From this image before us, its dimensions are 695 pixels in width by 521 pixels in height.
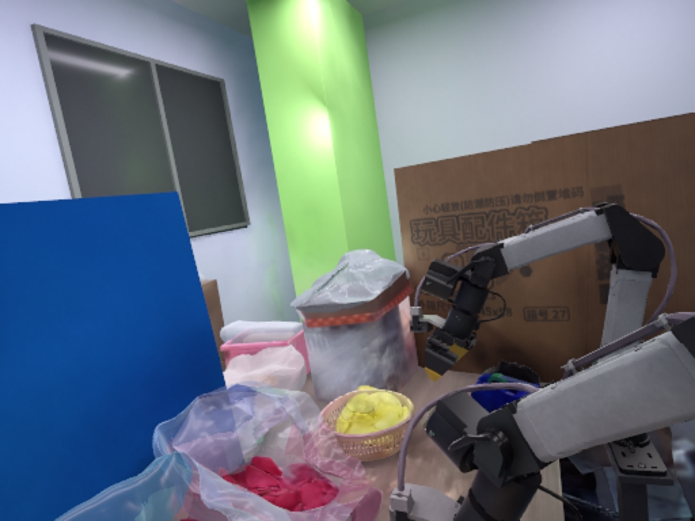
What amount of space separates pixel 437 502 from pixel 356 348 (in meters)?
0.629

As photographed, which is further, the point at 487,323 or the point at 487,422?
the point at 487,323

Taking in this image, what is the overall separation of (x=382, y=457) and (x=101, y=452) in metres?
0.516

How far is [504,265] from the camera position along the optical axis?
824 millimetres

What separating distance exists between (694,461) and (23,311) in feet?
5.027

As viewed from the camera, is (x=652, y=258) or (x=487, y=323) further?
(x=487, y=323)

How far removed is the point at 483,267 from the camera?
824 millimetres

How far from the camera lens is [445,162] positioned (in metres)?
1.200

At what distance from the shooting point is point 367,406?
1.021 m

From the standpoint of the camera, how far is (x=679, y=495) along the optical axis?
109.9cm

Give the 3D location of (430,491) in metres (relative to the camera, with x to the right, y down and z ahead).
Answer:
(0.100, 0.278, 0.532)

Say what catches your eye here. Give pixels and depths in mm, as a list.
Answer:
- plastic bag (353, 288): 1177 mm
- pink plastic basket (363, 455): 897 mm
- yellow foam slices (369, 404): 1024 mm
- red foam slices (274, 476): 847 mm

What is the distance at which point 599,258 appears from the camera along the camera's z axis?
102.3cm

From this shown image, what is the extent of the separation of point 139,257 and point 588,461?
128.1 cm

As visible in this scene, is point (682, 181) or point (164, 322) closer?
point (164, 322)

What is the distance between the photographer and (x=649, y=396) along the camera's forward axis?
29.9cm

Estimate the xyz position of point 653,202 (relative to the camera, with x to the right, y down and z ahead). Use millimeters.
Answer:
(662, -125, 959)

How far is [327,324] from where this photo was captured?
1125 mm
